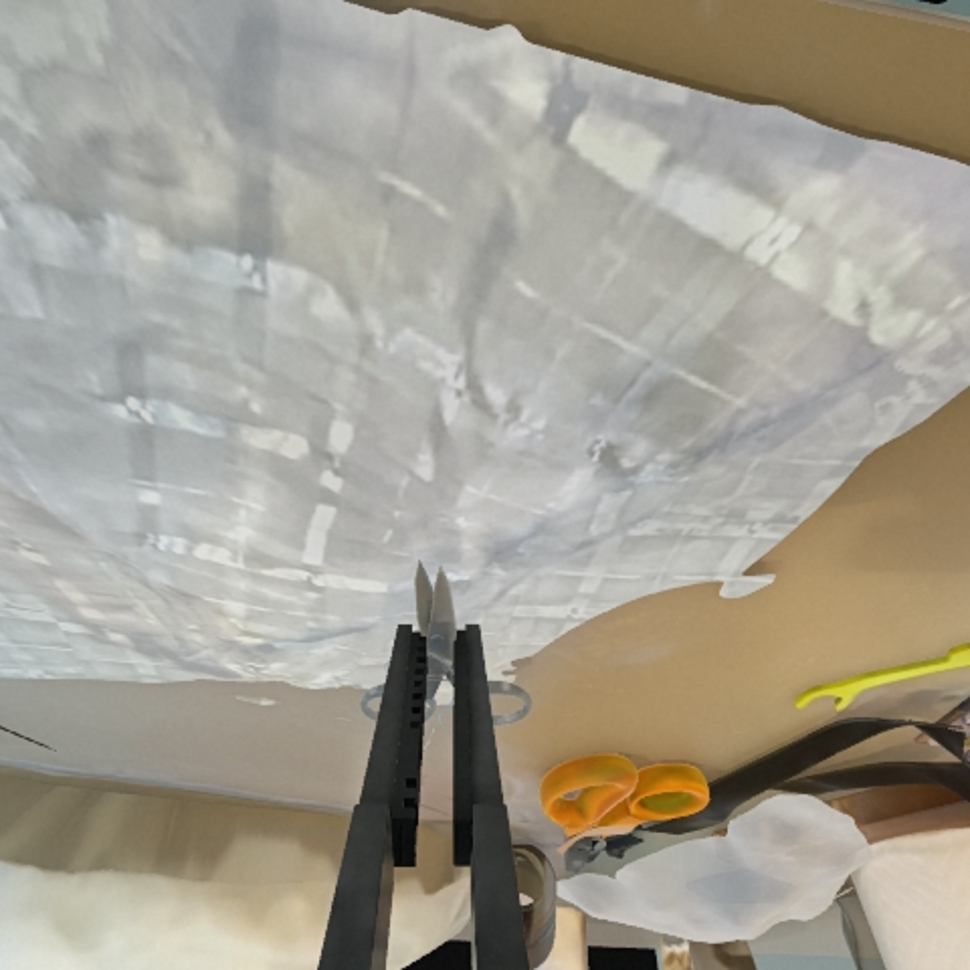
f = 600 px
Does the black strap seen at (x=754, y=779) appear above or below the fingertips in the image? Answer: Below
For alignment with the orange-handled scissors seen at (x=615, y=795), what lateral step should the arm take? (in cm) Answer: Right by 8.3 centimeters
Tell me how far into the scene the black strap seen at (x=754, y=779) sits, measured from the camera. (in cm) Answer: 30.3 centimeters
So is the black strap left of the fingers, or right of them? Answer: Right
